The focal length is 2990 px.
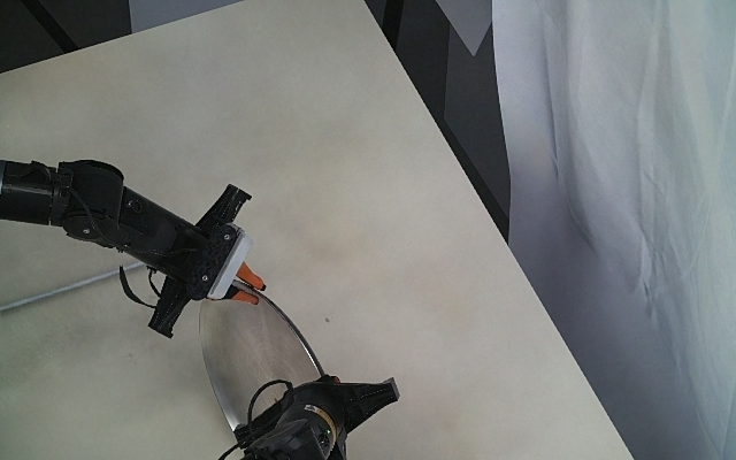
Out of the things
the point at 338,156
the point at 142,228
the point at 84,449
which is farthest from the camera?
the point at 338,156

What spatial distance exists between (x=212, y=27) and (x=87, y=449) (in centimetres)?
62.7

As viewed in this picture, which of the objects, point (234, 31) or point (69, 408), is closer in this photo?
point (69, 408)

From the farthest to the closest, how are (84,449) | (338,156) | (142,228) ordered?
(338,156) → (84,449) → (142,228)

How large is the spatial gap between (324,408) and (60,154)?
2.471 ft

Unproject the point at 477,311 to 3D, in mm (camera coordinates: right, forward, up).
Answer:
(123, 3345, -91)

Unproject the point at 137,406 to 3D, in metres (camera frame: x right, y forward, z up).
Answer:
(-0.251, 3.253, -0.192)

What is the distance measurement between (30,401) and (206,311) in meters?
0.25

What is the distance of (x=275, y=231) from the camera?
340.9 centimetres

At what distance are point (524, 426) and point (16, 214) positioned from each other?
2.212 ft

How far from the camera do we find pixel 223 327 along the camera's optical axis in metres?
3.15

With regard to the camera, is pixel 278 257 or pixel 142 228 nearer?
pixel 142 228

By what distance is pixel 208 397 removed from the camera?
10.706ft

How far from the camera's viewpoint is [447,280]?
3371mm

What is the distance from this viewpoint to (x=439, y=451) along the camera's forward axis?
10.583 ft

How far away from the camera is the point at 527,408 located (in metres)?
3.26

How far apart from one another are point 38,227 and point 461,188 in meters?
0.49

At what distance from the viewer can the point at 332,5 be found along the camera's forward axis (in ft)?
11.91

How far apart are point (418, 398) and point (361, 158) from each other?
1.138 feet

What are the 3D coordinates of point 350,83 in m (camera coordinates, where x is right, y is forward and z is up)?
(-0.021, 3.552, 0.174)

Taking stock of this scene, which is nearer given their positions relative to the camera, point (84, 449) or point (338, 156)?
point (84, 449)

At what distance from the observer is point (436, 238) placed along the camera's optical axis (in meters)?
3.41

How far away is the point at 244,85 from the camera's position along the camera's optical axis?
3.55m
